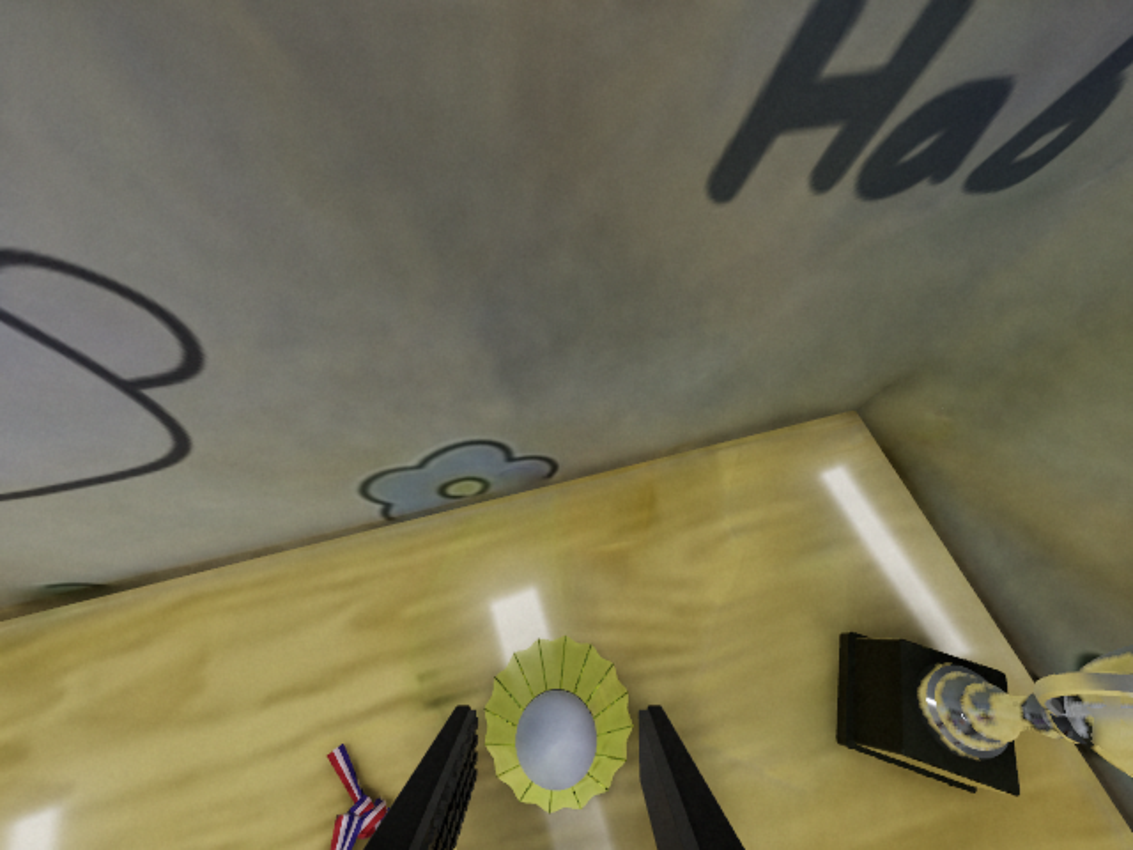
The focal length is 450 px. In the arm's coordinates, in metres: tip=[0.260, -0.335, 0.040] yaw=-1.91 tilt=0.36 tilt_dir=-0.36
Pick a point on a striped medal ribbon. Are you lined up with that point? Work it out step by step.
Striped medal ribbon: pixel (376, 815)
Spot straight below the gripper: (559, 735)
Offset right in the image ≈ -0.072 m
Offset up in the image ≈ -0.032 m
Image right, in the arm's axes = (cos(yaw), sin(yaw)) = (cos(-1.91), sin(-1.91)) = (-0.333, -0.943)
Image up, in the arm's axes = (-sin(yaw), cos(yaw)) = (0.943, -0.333)
Move = offset right × image right + offset up × image up = -0.072 × (-0.333, -0.943) + (-0.032) × (0.943, -0.333) = (-0.006, 0.079) m
Goal = tip + move = (0.260, -0.335) + (-0.006, 0.079) = (0.254, -0.256) m
Distance to move = √((-0.006)² + 0.079²) = 0.079 m
Lined up (within 0.02 m)? 0.079 ≥ 0.02, so no
